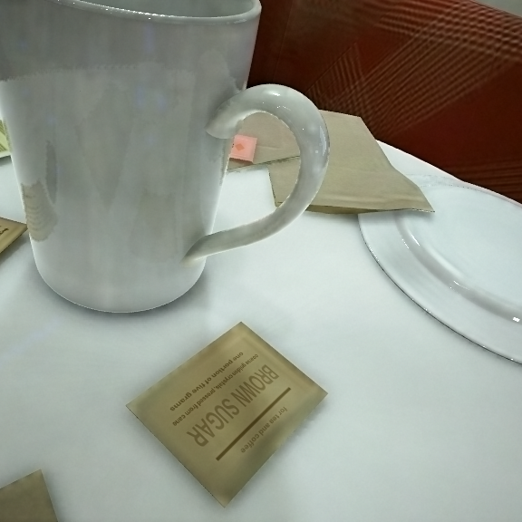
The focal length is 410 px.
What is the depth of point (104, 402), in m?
0.157
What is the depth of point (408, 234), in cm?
26.1
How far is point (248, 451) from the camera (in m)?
0.150
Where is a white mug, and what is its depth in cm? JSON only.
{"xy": [101, 150], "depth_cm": 12.5}
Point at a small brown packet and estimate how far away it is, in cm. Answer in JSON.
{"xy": [237, 412], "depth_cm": 15.9}
